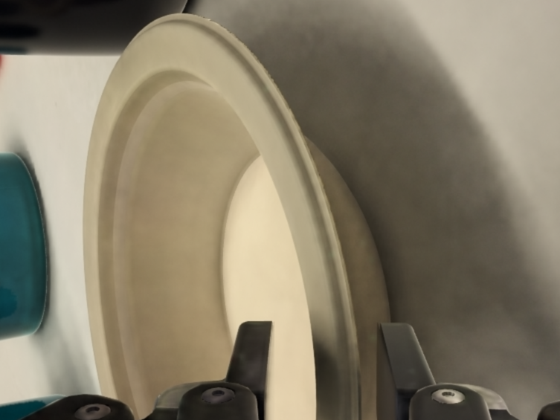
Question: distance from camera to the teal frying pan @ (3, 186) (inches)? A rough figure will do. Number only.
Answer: 19

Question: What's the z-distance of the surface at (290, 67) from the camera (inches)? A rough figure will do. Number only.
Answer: 9

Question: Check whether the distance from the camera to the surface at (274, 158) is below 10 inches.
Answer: Yes

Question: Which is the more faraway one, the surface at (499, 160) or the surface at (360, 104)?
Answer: surface at (360, 104)

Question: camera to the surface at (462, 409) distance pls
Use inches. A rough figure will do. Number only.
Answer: 5

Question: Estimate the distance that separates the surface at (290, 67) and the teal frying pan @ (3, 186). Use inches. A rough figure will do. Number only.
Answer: 11

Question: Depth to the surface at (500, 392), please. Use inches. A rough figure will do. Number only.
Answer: 7

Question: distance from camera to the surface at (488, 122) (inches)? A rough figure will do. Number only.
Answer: 7

